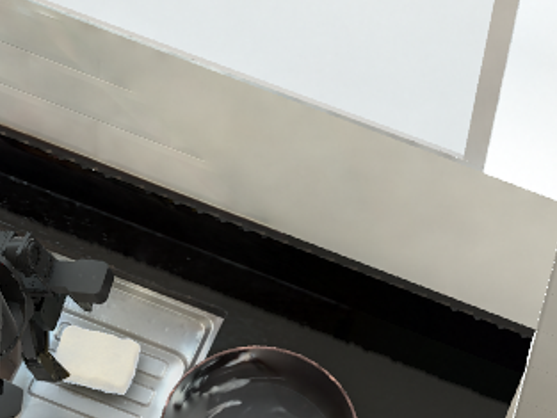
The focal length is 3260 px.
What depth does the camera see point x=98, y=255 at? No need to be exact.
Around 4.4 meters.
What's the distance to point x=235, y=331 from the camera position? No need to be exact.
Roughly 4.3 meters.
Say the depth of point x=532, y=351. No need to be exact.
Close to 4.3 meters.
